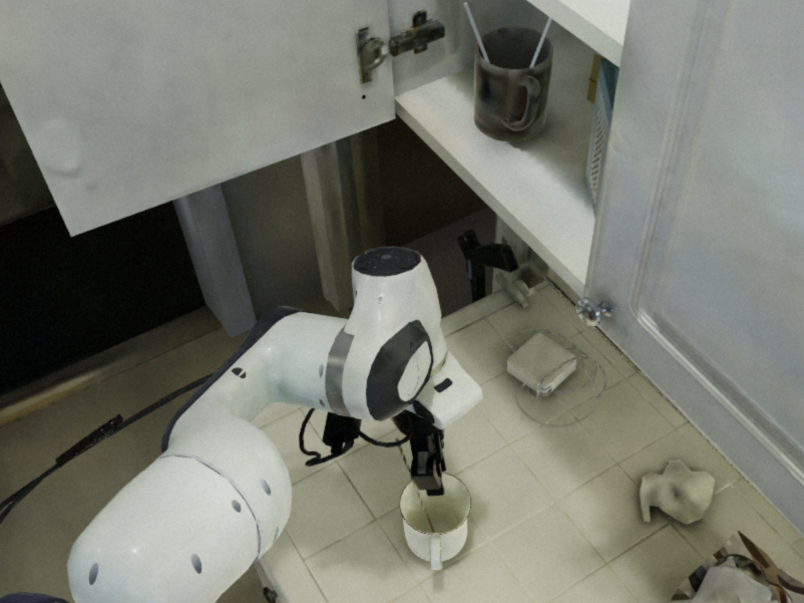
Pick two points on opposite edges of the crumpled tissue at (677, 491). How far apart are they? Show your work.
Actual size ≈ 9.6 cm
Edges: (639, 489), (712, 494)
Size in pixels = √((712 − 639)² + (494 − 489)²) = 73 px
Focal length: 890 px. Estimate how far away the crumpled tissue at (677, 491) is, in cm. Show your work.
Distance = focal length × actual size ÷ size in pixels = 890 × 9.6 ÷ 73 = 117.0 cm
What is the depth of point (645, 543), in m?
1.184
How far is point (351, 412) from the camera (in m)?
0.871
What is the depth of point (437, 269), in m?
2.779
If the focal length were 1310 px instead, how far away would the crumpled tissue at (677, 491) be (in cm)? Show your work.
Distance = focal length × actual size ÷ size in pixels = 1310 × 9.6 ÷ 73 = 172.3 cm
